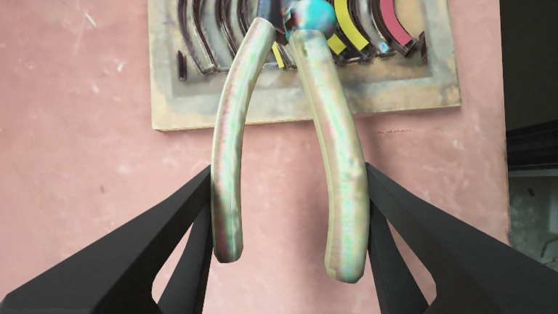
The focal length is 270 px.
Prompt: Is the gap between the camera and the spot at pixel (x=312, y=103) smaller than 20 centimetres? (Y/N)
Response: Y

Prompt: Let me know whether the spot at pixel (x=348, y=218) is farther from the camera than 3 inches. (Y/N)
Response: Y

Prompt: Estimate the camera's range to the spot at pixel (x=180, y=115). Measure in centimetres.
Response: Approximately 19.9 centimetres

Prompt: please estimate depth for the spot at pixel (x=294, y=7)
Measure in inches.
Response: Approximately 4.3 inches

